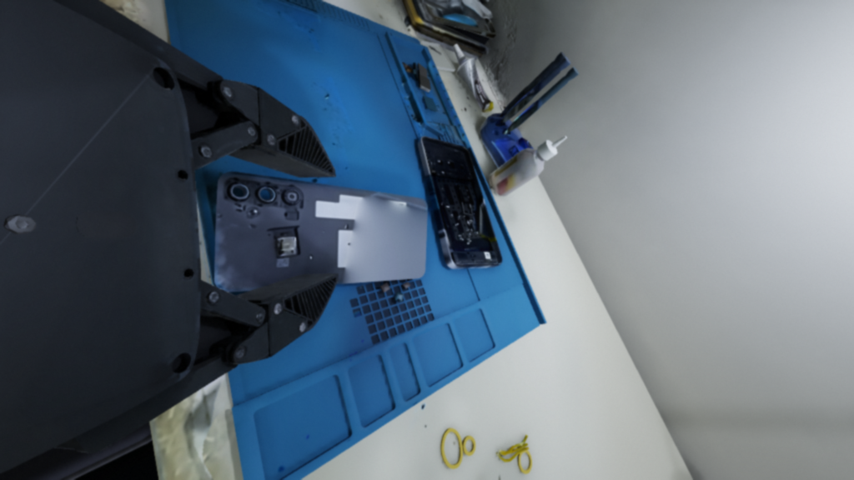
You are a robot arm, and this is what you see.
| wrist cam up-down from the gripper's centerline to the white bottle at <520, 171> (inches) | 2.9 up |
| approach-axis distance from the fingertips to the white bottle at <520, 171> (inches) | 6.3 |
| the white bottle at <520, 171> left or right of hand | right |
